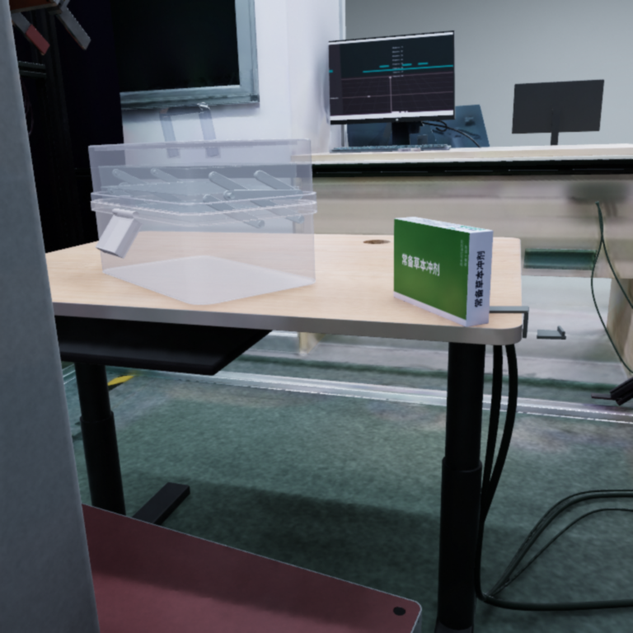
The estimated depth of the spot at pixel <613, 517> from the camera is 1.29m.
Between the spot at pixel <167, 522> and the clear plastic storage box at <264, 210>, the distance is 0.89m.
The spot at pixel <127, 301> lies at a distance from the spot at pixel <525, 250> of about 1.59m.
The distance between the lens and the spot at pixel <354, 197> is 2.13m.
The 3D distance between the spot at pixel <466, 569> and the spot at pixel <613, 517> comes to 0.53m.
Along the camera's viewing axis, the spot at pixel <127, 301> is 0.72m out.
